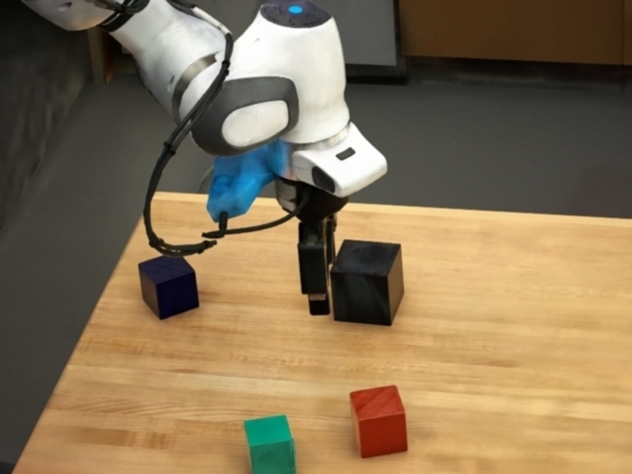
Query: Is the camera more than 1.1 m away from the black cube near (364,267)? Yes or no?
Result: yes
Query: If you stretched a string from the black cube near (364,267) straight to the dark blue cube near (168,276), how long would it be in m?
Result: 0.2
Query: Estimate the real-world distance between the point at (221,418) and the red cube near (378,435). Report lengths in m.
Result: 0.2
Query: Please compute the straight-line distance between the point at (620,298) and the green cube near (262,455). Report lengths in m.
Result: 0.5
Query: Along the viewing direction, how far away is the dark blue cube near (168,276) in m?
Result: 2.7
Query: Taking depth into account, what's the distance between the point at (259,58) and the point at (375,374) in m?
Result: 0.4
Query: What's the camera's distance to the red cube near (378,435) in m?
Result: 2.5
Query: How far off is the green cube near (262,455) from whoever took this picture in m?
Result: 2.5
